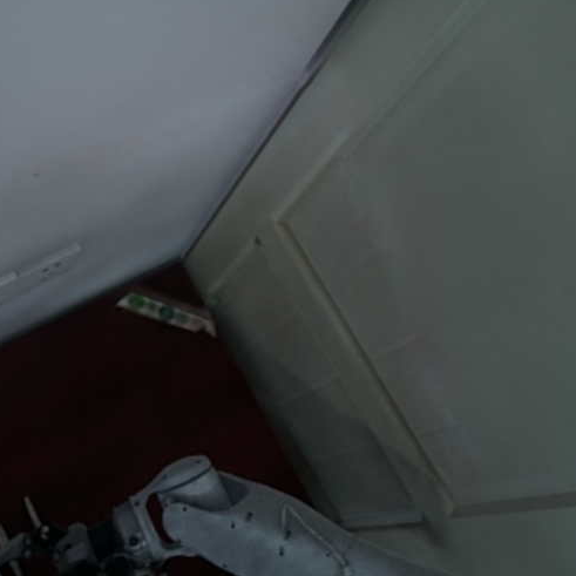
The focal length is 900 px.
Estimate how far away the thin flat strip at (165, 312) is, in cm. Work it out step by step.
True size ~ 15.6 cm
Edges: (121, 300), (214, 327)
Size in the image = sqrt((214 - 121)**2 + (327 - 300)**2) = 97 px
Distance from the camera = focal length * true size / size in the image = 900 * 15.6 / 97 = 144.7 cm
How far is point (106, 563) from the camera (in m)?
0.965
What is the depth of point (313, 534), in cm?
100.0
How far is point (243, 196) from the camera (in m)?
1.214
